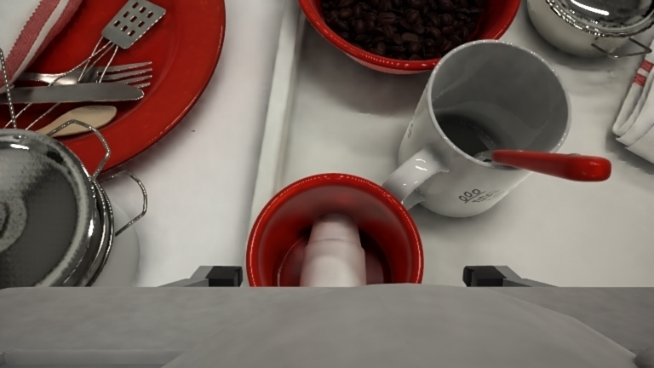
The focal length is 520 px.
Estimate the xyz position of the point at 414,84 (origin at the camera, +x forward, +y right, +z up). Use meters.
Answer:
(0.397, 0.067, 0.076)

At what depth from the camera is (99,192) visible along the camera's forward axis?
0.930ft

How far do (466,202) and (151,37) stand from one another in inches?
10.64

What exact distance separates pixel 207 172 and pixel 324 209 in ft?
0.326

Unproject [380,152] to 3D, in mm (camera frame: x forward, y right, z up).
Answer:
(377, 39, 23)

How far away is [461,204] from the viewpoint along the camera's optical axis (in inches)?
13.11

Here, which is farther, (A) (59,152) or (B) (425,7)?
(B) (425,7)

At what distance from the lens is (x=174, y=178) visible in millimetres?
371

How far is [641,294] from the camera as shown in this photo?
12.6 cm

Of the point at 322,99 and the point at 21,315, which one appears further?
the point at 322,99

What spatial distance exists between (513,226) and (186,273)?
0.744 ft

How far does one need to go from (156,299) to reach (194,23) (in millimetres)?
313

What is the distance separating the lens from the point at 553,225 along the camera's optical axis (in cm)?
36.4

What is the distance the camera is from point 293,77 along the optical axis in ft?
1.244

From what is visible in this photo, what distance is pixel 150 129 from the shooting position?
0.356 meters

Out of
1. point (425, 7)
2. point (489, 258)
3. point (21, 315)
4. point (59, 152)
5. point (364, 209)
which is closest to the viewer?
point (21, 315)

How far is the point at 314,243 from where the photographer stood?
319 mm
